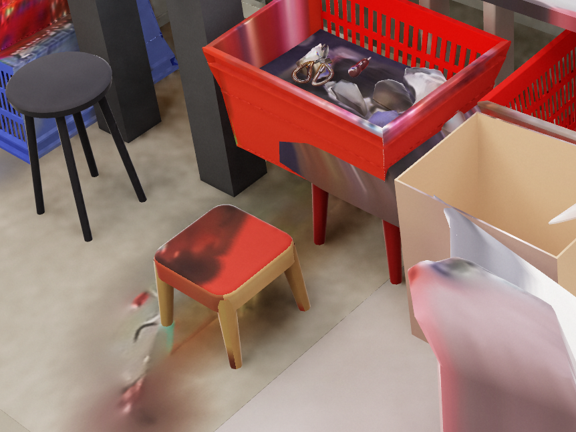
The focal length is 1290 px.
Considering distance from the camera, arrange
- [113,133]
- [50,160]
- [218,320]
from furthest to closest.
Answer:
[50,160]
[113,133]
[218,320]

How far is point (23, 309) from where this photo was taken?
11.356ft

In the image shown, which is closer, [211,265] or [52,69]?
[211,265]

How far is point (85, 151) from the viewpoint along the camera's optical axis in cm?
380.2

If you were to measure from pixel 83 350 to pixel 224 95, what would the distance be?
2.453 ft

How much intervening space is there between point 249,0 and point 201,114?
74.4 centimetres

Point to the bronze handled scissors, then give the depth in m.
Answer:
(321,68), 3.351 m

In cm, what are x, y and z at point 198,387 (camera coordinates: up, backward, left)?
(-41.9, -317.1, 21.8)

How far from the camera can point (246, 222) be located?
326.9 cm

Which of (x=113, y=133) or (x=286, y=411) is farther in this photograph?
(x=113, y=133)

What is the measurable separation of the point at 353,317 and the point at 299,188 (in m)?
0.564

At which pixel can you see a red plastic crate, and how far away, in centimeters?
[251,102], 327.1 centimeters

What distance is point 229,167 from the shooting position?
366.3 cm

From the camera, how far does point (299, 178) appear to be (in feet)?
12.355

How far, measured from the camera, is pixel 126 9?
3776mm

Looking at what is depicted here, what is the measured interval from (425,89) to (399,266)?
464 mm

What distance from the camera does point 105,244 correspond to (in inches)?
143.01

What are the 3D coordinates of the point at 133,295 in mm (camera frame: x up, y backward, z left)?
(-211, -3456, 411)

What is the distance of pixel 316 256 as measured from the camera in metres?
3.495
